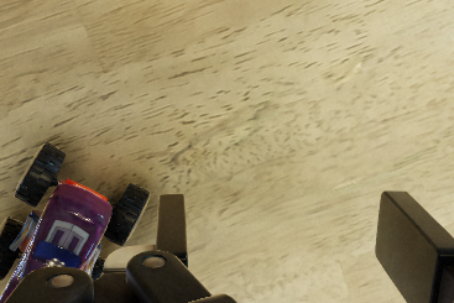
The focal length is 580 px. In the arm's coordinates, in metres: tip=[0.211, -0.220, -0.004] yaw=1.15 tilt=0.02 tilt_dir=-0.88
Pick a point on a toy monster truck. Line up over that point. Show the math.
Toy monster truck: at (81, 235)
Going straight down, the gripper lands at: (244, 120)
Error right in the picture ≈ -0.068 m
Error up in the picture ≈ -0.034 m
Picture right, in the arm's axes = (cos(yaw), sin(yaw)) = (cos(1.15), sin(1.15)) = (0.408, 0.913)
Picture up, in the arm's axes = (-sin(yaw), cos(yaw)) = (-0.913, 0.408)
Move = error right × picture right + error up × picture up = -0.068 × (0.408, 0.913) + (-0.034) × (-0.913, 0.408) = (0.003, -0.076) m
Target = tip + move = (0.211, -0.220) + (0.003, -0.076) = (0.214, -0.296) m
Length of the move = √(0.003² + (-0.076)²) = 0.076 m
Lined up already (within 0.02 m)? 0.076 ≥ 0.02, so no
